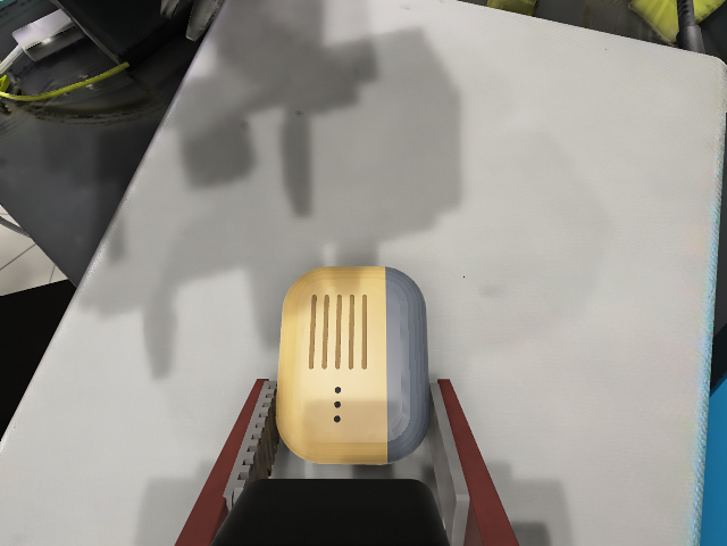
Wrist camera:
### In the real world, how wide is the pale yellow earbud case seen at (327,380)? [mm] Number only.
46

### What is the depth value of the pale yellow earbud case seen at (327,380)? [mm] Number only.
118

